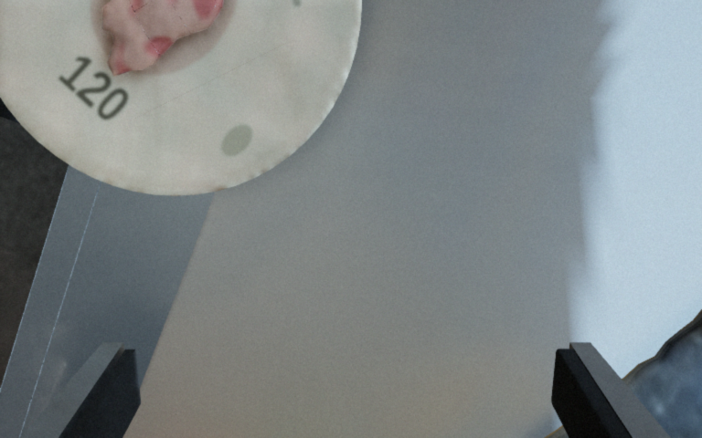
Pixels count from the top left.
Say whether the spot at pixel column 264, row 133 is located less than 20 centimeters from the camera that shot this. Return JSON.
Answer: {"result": true}
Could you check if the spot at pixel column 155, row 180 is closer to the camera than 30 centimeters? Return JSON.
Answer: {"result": true}
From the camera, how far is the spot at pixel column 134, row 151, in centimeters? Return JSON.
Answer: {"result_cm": 17.0}
